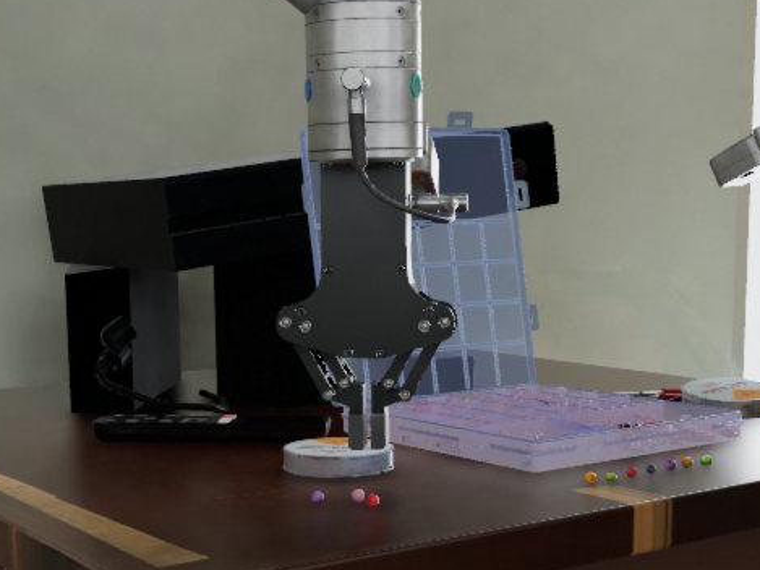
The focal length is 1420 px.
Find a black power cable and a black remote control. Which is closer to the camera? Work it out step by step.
Black power cable: pixel (101, 373), depth ≈ 104.4 cm
Black remote control: pixel (227, 428), depth ≈ 94.7 cm
Comparison: 94.7 < 104.4
Answer: black remote control
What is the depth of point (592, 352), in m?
1.643
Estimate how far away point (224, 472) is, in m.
0.855
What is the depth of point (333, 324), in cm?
71.7
